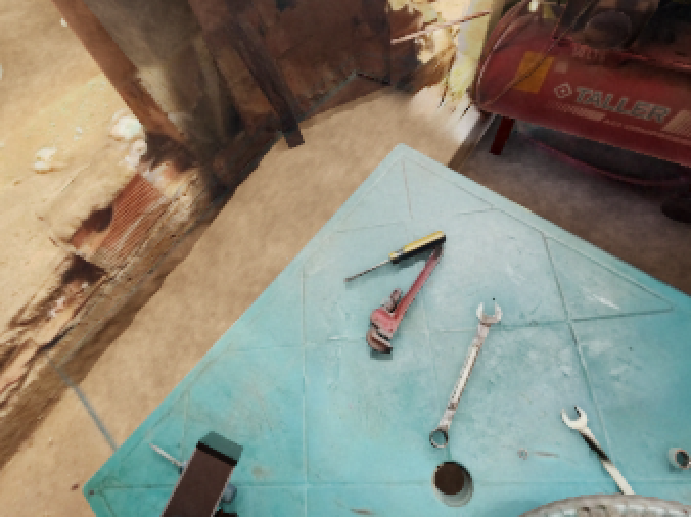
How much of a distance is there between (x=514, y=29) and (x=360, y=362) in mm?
1050

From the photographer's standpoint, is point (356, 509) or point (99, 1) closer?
point (356, 509)

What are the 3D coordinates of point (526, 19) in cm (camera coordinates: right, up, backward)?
(49.3, 66.6, -108.9)

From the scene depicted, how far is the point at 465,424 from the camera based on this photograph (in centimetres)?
53.2

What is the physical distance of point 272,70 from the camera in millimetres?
1118

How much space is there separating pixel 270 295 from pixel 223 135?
0.899 meters

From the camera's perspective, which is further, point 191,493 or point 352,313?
point 352,313

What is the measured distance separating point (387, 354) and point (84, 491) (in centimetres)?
49.5

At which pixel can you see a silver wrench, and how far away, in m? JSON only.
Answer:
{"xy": [577, 424], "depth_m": 0.513}

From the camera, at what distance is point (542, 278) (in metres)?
0.581

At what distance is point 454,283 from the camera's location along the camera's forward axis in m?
0.594

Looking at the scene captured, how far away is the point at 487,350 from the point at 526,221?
20.7 cm

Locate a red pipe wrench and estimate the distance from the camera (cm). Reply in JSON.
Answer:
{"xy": [383, 317], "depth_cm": 57.0}

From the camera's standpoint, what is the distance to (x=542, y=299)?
572mm

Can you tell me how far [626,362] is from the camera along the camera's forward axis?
21.08 inches

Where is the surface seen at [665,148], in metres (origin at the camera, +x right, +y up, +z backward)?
(0.854, 0.300, -1.107)

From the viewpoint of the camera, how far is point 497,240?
1.993 ft

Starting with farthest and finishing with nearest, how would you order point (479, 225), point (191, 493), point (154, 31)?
point (154, 31) > point (479, 225) > point (191, 493)

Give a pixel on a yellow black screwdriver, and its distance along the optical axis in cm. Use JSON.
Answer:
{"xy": [422, 246], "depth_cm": 59.6}

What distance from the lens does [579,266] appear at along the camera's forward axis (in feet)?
1.906
